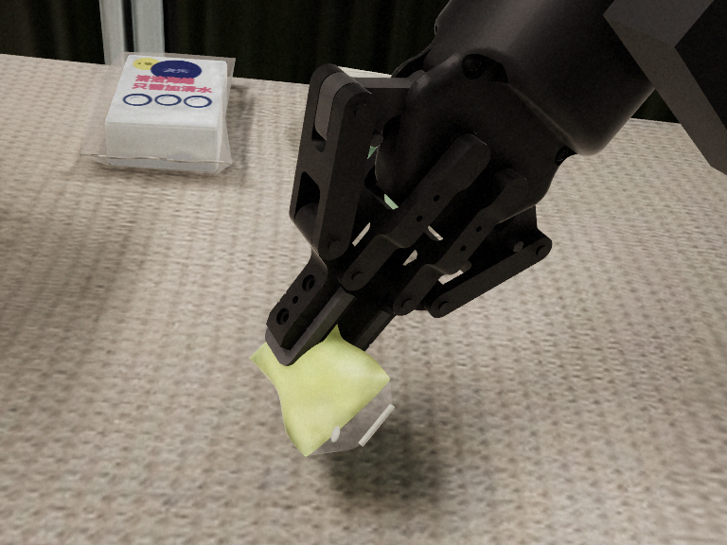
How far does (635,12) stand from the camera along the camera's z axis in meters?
0.19

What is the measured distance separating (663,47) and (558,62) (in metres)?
0.05

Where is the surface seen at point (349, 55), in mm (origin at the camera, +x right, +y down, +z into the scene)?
(-16, -260, 907)

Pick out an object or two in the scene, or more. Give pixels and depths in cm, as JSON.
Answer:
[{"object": "white sponge pack", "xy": [189, 130], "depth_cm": 46.7}, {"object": "yellow-green packet", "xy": [356, 387], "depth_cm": 26.7}]

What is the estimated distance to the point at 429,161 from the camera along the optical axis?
0.836 feet

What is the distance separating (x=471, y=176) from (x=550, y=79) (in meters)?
0.04

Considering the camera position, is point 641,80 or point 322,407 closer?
point 641,80

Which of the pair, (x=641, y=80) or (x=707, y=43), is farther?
(x=641, y=80)

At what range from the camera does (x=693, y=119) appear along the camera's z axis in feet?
0.74

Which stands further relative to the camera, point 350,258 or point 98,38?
point 98,38

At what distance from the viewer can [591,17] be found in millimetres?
229

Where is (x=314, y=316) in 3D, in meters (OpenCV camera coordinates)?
(-0.018, 0.016, 0.276)

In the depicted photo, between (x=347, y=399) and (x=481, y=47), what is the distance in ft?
0.41

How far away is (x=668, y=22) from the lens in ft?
0.61

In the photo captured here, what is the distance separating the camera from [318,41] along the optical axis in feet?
2.94

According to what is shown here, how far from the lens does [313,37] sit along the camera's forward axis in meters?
0.89

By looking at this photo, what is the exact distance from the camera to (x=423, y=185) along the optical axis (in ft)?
0.84

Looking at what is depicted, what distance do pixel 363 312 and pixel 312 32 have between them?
673 millimetres
